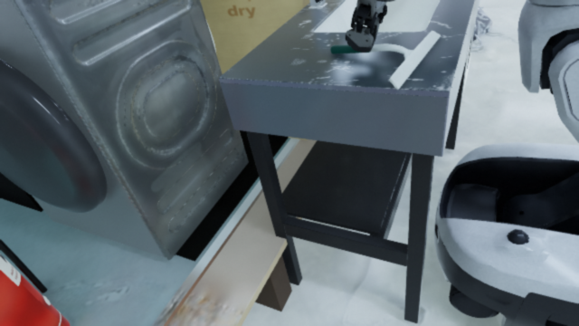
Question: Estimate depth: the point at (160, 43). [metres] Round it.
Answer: 1.02 meters

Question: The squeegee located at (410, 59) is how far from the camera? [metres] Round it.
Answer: 0.74 meters

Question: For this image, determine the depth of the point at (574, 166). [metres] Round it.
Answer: 1.12 meters

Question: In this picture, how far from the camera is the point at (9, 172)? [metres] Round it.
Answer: 1.09 meters

